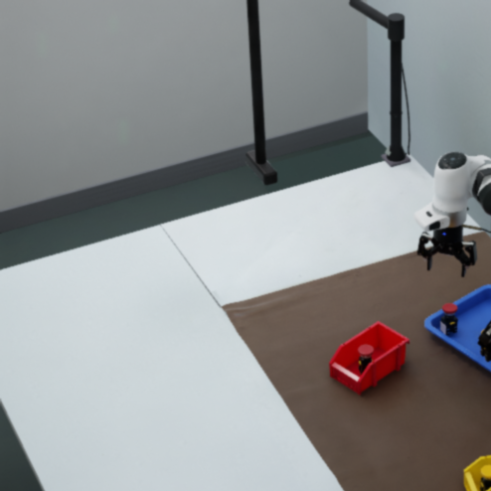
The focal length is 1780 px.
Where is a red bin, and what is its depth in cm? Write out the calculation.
Pixel: (342, 362)
Endpoints: (336, 379), (402, 335)
Size in the image = √((402 − 336)² + (379 − 335)²) = 79 px
Actual size ≈ 19.9 cm
Depth = focal length × actual size ÷ size in the image = 1780 × 19.9 ÷ 79 = 448.4 cm
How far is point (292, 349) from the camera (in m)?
4.555
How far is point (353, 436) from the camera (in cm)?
428.5
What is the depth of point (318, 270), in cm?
483.3
